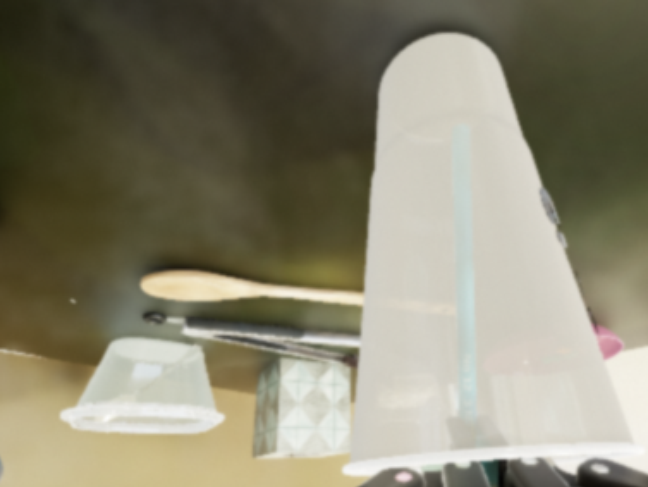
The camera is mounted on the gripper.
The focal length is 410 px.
Input: How far is the frosted plastic cup located at [487, 248] from where the picture was taken?
Output: 12 cm
Input: How long would a straight line from the frosted plastic cup located at [487, 248] to the patterned tissue box located at [301, 427] be?
Output: 50 cm
Input: Could you estimate how far the patterned tissue box located at [301, 427] is from the camera?
Output: 54 cm
Input: Which is at less depth: the wooden spoon located at [160, 284] or the point at [258, 393]?
Output: the wooden spoon located at [160, 284]
Input: distance camera the point at [588, 183]
Output: 26 cm
